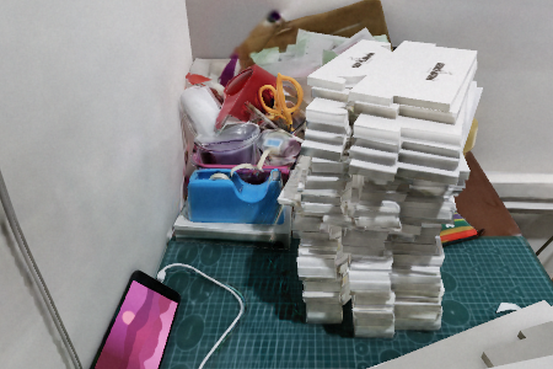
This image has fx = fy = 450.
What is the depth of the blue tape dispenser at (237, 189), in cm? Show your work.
Actual size ≈ 9.4 cm
Opposite edges: (236, 223), (238, 166)
Apparent size = sqrt((238 - 236)^2 + (223 - 166)^2) = 57 px
Distance from the camera = focal length * actual size / apparent size = 450 * 9.4 / 57 = 74.2 cm
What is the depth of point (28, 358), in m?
0.39
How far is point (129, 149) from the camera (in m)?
0.61
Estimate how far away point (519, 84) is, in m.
0.97
